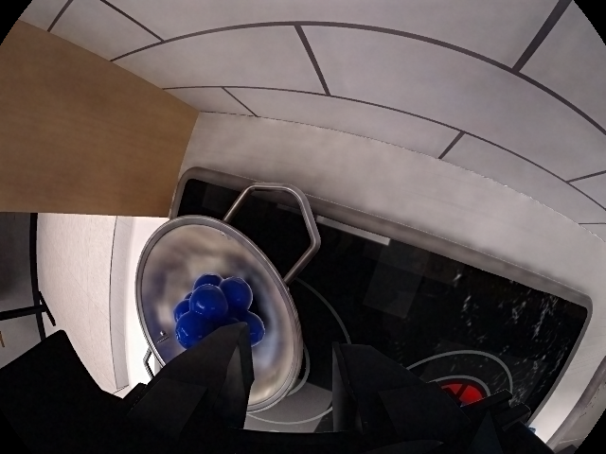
Query: Distance of the surface at (x=205, y=187) relative to the surface at (x=421, y=411)?
a) 287 mm
b) 198 mm
c) 417 mm
d) 137 mm
Result: d)
Query: The surface at (x=154, y=244) further away than the surface at (x=205, y=187)?
a) Yes
b) No
Result: b)
Query: closer to camera: the surface at (x=269, y=25) or the surface at (x=485, y=353)?
a) the surface at (x=269, y=25)
b) the surface at (x=485, y=353)
Result: a)
Query: How much larger is the depth of the surface at (x=385, y=321) than that of the surface at (x=69, y=344)?
a) 178 mm
b) 339 mm
c) 93 mm
Result: c)
Query: So how far away from us is the surface at (x=421, y=411) in this picture?
a) 13 mm
b) 27 mm
Result: b)
